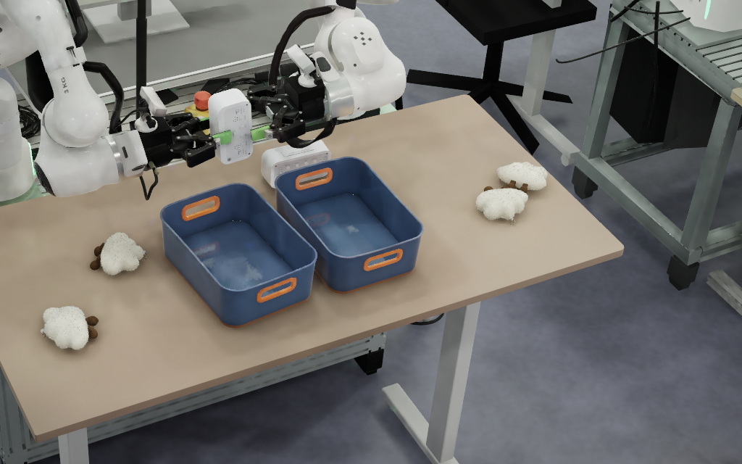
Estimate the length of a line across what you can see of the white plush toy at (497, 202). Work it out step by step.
Physical size: about 9.7 cm
Edge pixels: (476, 197), (523, 209)
Size in pixels = sqrt((523 - 476)^2 + (209 - 197)^2) = 49 px
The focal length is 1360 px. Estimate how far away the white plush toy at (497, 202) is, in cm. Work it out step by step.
Distance = focal length * physical size / size in pixels = 1360 * 9.7 / 49 = 269.2 cm
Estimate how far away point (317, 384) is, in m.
3.57
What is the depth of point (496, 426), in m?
3.51
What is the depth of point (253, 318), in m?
2.43
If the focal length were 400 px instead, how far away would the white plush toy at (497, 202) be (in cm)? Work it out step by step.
Distance = focal length * physical size / size in pixels = 400 * 9.7 / 49 = 79.2 cm
